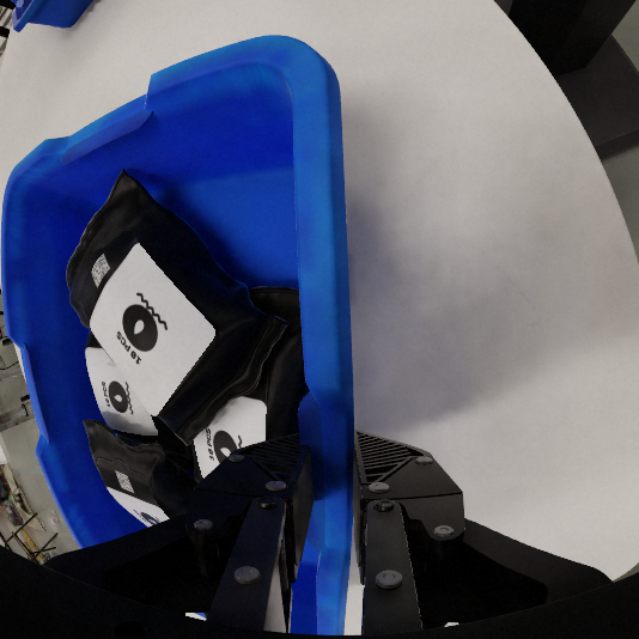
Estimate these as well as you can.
Q: Which is nearer to the camera, would you say: point column 622, row 111 or the black packet near column 153, row 338? Reply in plain English.
A: The closer one is the black packet near column 153, row 338.
Q: How far into the scene is point column 385, row 470, counting from the camera? Reply in plain English.
A: I'd say 3.5 inches.
Q: Point column 558, row 36 is how far from the camera? Reply in plain English.
A: Around 12.7 inches.
Q: How far away does point column 592, row 478 sit from the point where this was shot? Reply in plain English.
A: That's 5.5 inches.
Q: Say which is more distant from the camera: point column 595, row 239 or point column 121, row 67. Reply in plain English.
A: Point column 121, row 67 is more distant.
Q: What's the camera's distance to point column 345, row 466? Reply in plain English.
A: 4.3 inches from the camera.
Q: Distance, the black packet near column 153, row 338 to point column 558, row 36? Reply in plain English.
A: My estimate is 28.1 inches.
